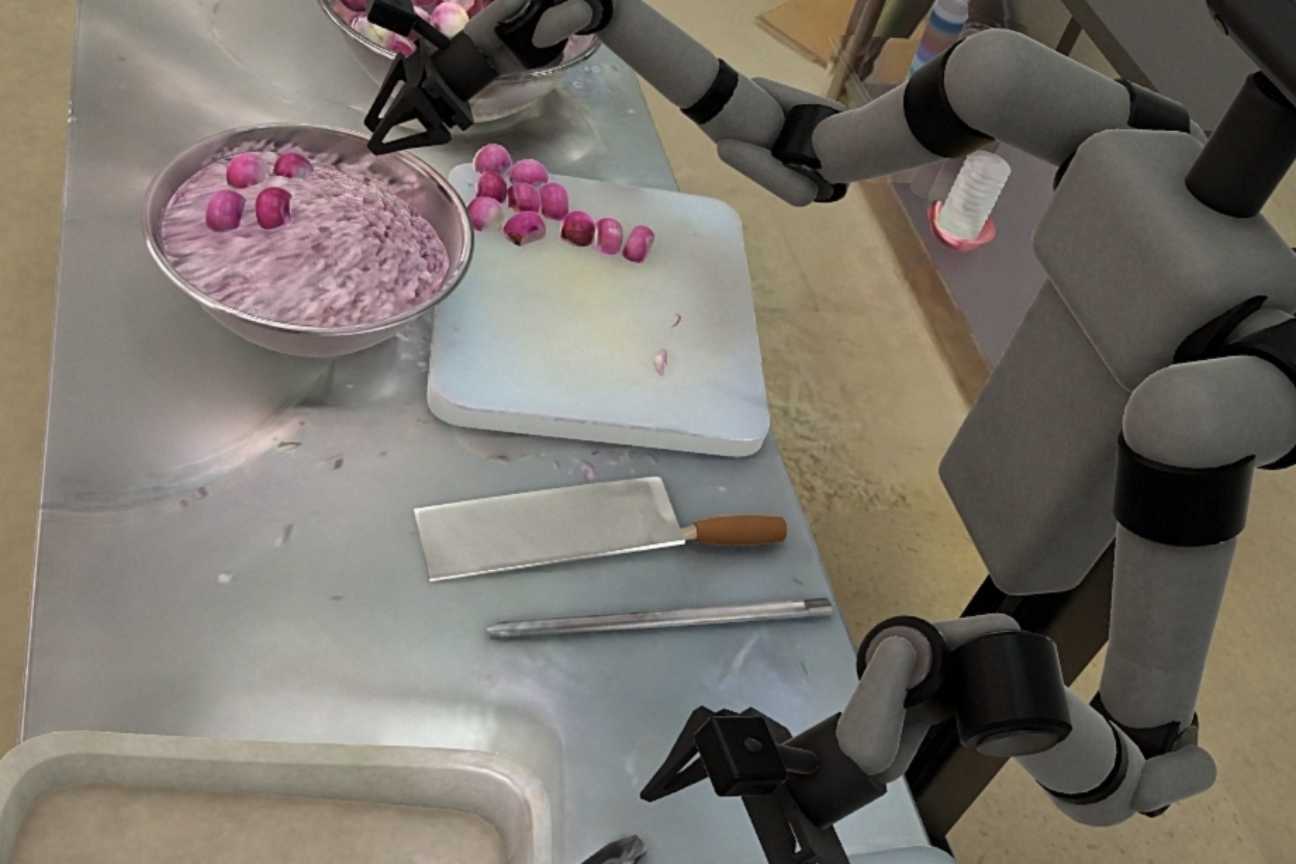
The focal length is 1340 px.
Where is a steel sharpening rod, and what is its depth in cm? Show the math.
Pixel: (643, 617)
Opposite edges: (485, 630), (831, 606)
Size in the image = √((831 - 485)² + (630 - 606)²) = 347 px
True size ≈ 32.6 cm
Depth = focal length × true size / size in the image = 1340 × 32.6 / 347 = 125.9 cm
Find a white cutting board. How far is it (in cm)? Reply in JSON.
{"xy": [584, 342], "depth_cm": 140.0}
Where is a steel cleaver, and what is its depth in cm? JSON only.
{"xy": [546, 534], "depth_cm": 124.3}
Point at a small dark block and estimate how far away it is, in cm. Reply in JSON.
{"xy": [605, 861], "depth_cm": 103.8}
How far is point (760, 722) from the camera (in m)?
0.78
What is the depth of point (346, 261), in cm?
128.2
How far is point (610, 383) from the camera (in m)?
1.37
